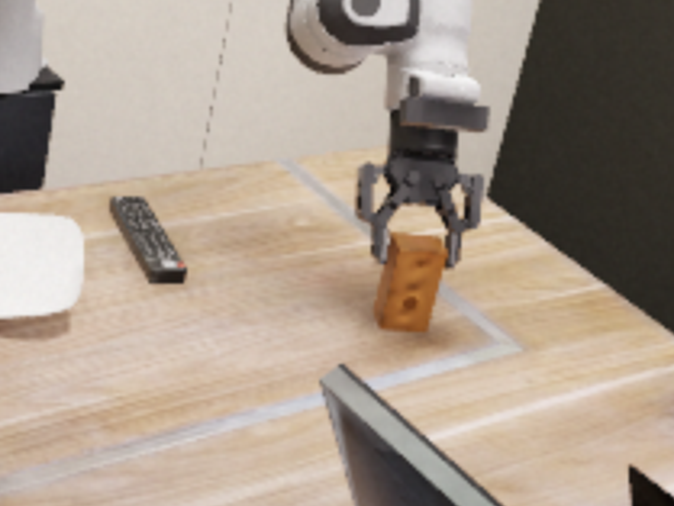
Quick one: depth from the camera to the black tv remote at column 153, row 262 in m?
Around 1.72 m
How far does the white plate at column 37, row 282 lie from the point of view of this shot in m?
Around 1.67 m
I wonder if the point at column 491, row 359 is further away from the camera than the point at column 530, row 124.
No
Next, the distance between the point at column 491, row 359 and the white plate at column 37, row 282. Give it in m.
Around 0.48 m
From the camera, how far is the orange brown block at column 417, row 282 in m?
Around 1.71 m
